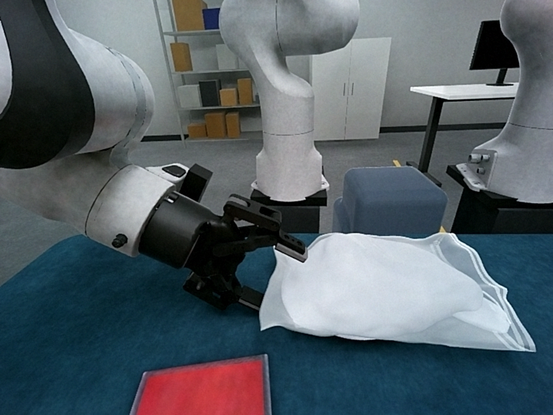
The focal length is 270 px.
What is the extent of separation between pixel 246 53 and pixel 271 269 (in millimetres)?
388

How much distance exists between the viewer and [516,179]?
545 millimetres

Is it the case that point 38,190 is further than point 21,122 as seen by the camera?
Yes

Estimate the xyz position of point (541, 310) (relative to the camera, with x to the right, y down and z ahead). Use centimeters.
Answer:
(32.5, 12.6, 33.5)

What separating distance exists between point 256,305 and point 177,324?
0.104 meters

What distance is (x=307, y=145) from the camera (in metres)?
0.566

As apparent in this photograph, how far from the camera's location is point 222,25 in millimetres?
493

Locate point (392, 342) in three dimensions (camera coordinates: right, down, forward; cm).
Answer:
(13.0, 15.1, 30.6)

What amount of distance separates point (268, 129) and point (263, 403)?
45.6cm

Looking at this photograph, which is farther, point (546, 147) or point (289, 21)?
point (546, 147)

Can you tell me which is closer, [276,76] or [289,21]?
[289,21]

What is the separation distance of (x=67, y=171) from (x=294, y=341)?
287 mm

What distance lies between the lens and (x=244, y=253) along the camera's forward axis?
0.298 metres

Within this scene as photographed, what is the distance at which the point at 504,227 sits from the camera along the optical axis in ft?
1.868

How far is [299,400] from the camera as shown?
0.847 feet

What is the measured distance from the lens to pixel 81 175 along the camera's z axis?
25.0cm

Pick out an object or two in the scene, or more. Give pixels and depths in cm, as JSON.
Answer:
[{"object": "white bag", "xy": [468, 305], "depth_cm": 28.7}]

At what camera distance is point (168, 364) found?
29.5cm
